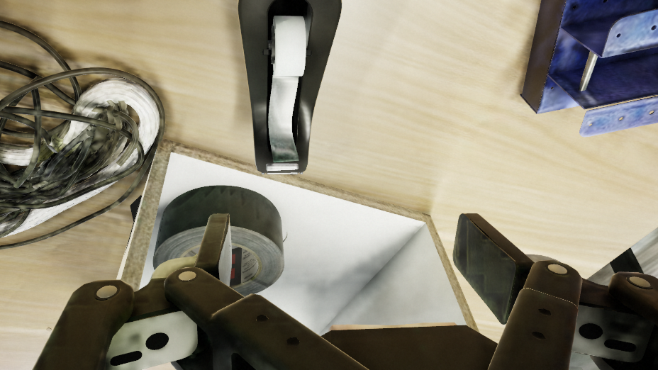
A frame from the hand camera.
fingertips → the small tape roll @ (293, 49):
140 mm
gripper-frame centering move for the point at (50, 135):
left 214 mm and down 16 mm
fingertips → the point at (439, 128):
271 mm
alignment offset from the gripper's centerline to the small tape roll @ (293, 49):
left 10 mm and up 60 mm
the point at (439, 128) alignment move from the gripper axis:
right 138 mm and down 21 mm
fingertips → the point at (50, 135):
300 mm
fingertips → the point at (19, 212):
389 mm
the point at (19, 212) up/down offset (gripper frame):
down 105 mm
